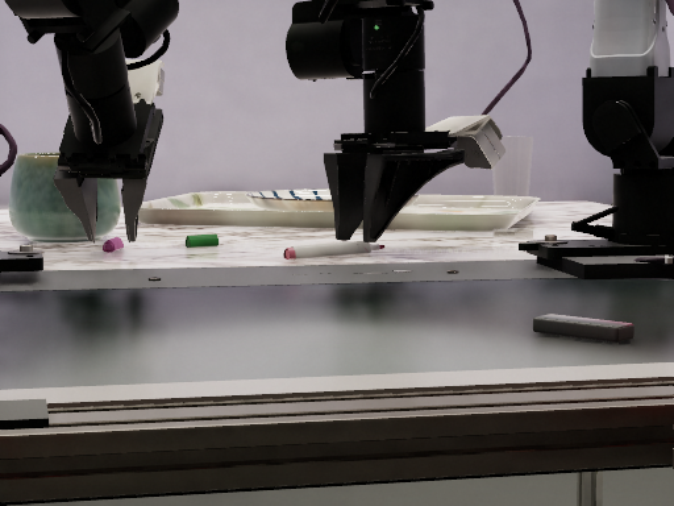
Question: Estimate, in the real 3D scene, the distance from the leaf patterned tray seen at (x=232, y=214) to the white pen seen at (x=290, y=253). I need it in centimeters.
Answer: Roughly 35 cm

Question: Between the surface at (x=253, y=135) and the dark grey block seen at (x=568, y=327), which is further from where the shot was taken?
Answer: The surface at (x=253, y=135)

Question: At what distance from the camera does the white pen seen at (x=290, y=253) appear? I need it in centimeters.
Answer: Roughly 132 cm

Question: In this image, which is closer: the surface at (x=286, y=178) or the leaf patterned tray seen at (x=232, y=214)?
Answer: The leaf patterned tray seen at (x=232, y=214)

Question: Depth to the green pen cap seen at (x=198, y=239), please. I need it in centimeters.
Answer: Roughly 143 cm

Question: Along the viewing direction, how far away is the surface at (x=485, y=16)? I need it in centimeters.
Answer: Roughly 205 cm

